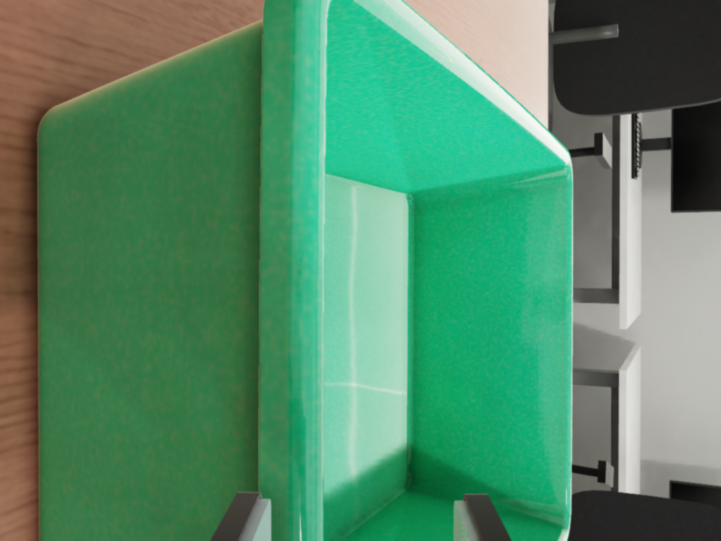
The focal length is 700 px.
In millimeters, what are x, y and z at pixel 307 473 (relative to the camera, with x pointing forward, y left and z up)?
(169, 13, -49)

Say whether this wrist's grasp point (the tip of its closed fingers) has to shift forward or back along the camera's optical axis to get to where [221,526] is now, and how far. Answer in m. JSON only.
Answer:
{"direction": "back", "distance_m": 0.022}

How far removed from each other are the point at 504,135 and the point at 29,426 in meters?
0.281

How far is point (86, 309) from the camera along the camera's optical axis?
23.0 cm

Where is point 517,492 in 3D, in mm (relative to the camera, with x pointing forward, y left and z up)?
(539, -121, -170)

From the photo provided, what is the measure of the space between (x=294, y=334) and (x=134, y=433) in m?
0.082

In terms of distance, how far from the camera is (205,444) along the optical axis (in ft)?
0.655

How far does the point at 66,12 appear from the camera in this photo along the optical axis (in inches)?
10.20

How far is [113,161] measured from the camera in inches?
8.75

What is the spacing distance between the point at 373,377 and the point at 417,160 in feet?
0.530

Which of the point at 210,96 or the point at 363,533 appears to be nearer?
the point at 210,96

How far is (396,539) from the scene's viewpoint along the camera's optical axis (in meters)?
0.467

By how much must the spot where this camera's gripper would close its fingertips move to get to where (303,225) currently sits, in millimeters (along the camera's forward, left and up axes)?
(20, 14, 72)

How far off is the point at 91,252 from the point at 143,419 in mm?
57

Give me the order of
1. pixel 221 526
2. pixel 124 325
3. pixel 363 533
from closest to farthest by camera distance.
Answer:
pixel 221 526 → pixel 124 325 → pixel 363 533

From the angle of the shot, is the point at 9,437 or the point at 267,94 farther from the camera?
the point at 9,437

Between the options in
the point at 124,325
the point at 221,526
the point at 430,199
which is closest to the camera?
the point at 221,526

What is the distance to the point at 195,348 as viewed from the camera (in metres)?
0.202

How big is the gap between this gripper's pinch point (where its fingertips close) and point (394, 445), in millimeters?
399

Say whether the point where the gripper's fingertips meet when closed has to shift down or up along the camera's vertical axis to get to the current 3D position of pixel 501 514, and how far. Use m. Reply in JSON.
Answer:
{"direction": "down", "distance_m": 0.123}

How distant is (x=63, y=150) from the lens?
0.236 metres

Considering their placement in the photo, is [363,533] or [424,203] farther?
[424,203]

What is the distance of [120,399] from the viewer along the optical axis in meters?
0.221

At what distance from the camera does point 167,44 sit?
30.9 cm

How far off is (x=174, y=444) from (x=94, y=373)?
4.2 centimetres

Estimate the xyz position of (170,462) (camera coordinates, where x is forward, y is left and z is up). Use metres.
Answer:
(0.208, 0.057, -0.057)

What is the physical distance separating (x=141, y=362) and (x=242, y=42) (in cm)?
10.0
